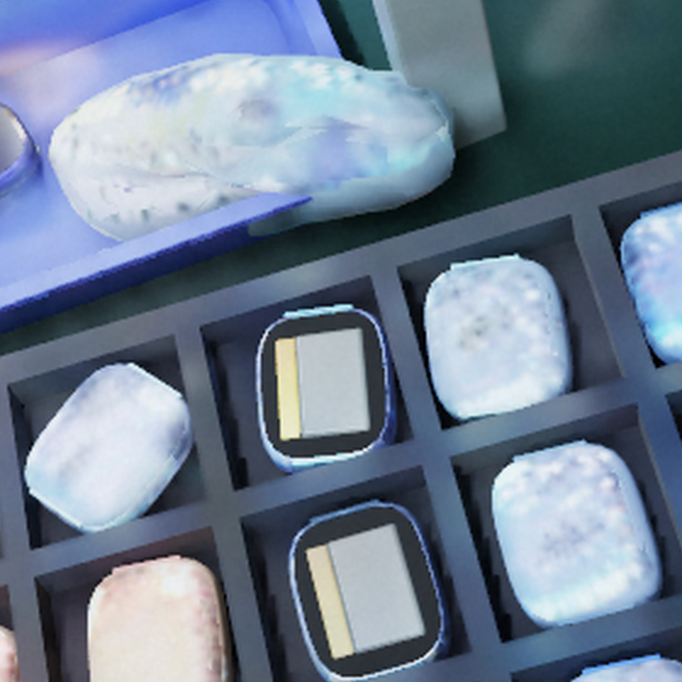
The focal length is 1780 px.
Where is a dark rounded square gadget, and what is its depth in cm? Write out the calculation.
Pixel: (349, 407)
Edge pixels: (258, 397), (394, 379)
Size in pixels = √((394 − 258)² + (397 − 379)²) = 137 px
Physical size ≈ 4.5 cm
Depth = focal length × physical size / size in pixels = 1780 × 4.5 / 137 = 58.5 cm
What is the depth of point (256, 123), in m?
0.686
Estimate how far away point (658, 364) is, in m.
0.576
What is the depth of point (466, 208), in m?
0.714
